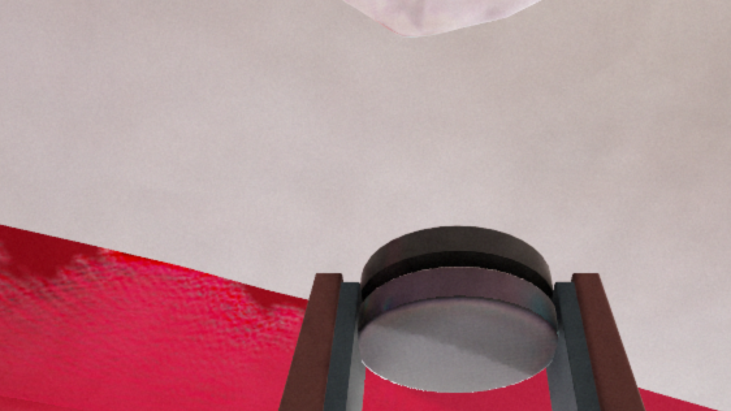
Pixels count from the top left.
**open gripper how much for the grey disc @ (x=472, y=293)?
(a) 3.0 centimeters
(b) 6.0 centimeters
(c) 23.6 centimeters
(d) 11.9 centimeters**
a

**How far away does the grey disc @ (x=472, y=293) sit from the point where this was shot?
(a) 9.5 centimeters
(b) 4.7 centimeters**
a

